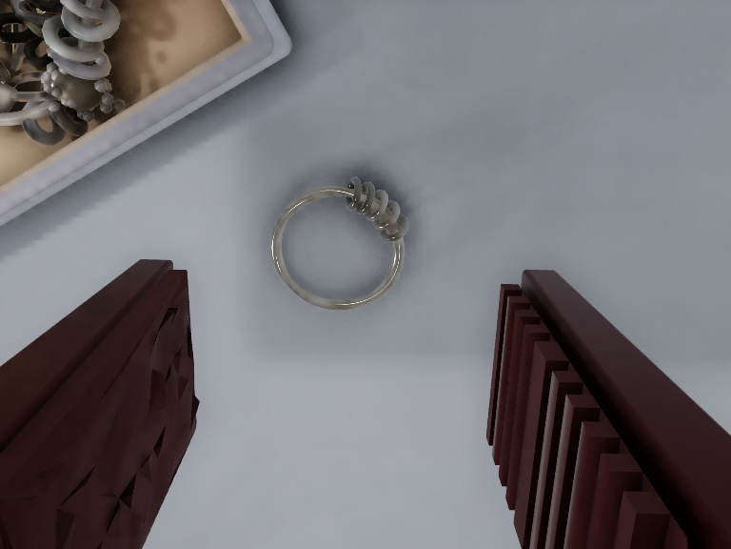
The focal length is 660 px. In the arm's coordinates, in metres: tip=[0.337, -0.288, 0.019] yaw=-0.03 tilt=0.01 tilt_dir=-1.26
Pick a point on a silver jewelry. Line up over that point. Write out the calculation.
Silver jewelry: pixel (357, 198)
Spot straight below the gripper: (351, 257)
Error right in the image ~ 0.001 m
Error up in the image ~ 0.013 m
Image right, in the arm's axes = (cos(yaw), sin(yaw)) = (cos(-0.03), sin(-0.03)) = (1.000, -0.030)
Image up, in the arm's axes = (-sin(yaw), cos(yaw)) = (0.030, 1.000)
Move = error right * image right + error up * image up = 0.001 * (1.000, -0.030) + 0.013 * (0.030, 1.000) = (0.001, 0.013) m
Target = tip + move = (0.337, -0.288) + (0.001, 0.013) = (0.338, -0.275) m
Distance to move = sqrt(0.001**2 + 0.013**2) = 0.013 m
Lined up before the move (within 0.02 m)? 0.013 < 0.02, so yes
